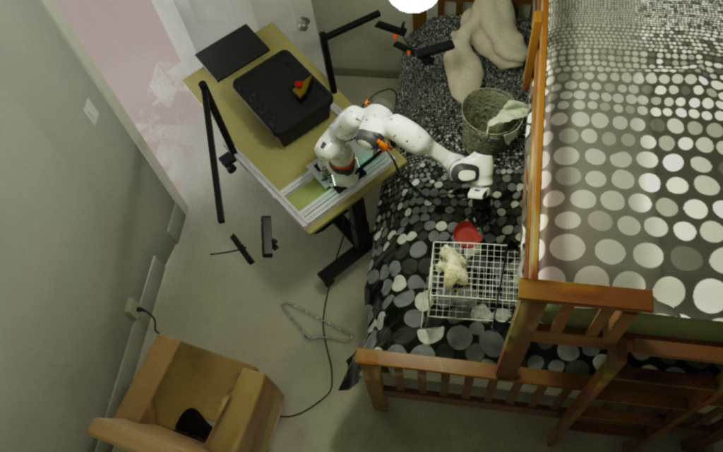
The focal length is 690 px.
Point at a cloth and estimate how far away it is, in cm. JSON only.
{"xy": [507, 116], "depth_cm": 311.7}
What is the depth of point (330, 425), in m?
3.637
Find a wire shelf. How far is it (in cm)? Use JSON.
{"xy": [433, 253], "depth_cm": 281.0}
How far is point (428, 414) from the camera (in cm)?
361.6
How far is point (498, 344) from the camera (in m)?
2.948
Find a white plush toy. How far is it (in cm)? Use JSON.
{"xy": [457, 272], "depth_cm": 265.2}
